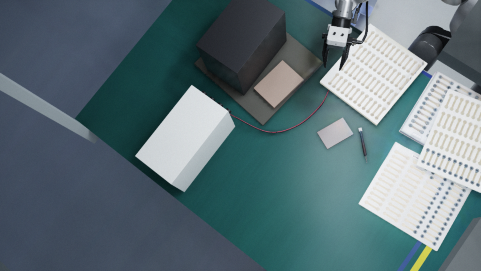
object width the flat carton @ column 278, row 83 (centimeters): 13
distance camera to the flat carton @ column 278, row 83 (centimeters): 153
